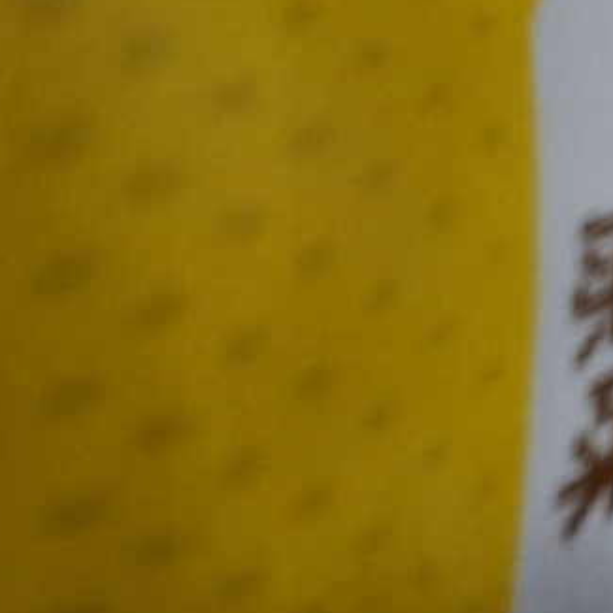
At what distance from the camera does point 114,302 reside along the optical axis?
0.204 ft

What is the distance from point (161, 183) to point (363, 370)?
0.055 ft

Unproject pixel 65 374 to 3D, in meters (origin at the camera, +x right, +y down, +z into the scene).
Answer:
(-0.012, 0.003, 0.063)

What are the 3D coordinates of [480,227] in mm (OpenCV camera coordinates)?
(10, -5, 70)

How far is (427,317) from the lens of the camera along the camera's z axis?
7.0cm

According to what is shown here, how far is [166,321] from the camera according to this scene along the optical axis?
6.3 cm

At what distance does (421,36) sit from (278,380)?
20 mm

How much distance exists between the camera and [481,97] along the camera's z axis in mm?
68

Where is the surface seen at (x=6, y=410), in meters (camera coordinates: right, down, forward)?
(-0.015, 0.005, 0.063)

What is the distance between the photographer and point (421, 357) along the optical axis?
71 millimetres

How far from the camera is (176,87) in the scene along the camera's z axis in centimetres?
5.8

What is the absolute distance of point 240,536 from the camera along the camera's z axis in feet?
0.23

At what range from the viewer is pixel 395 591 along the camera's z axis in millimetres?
77

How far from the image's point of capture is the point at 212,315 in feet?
0.21

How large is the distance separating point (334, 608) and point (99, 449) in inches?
0.73

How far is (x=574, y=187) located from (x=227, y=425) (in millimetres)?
25
